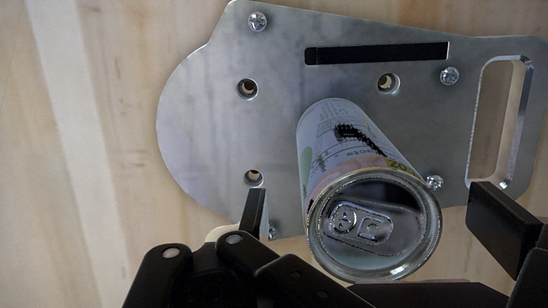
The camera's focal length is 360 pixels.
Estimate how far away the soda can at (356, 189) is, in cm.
14.0
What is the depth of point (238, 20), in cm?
24.0
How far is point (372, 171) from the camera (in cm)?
12.9
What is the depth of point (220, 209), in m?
0.29
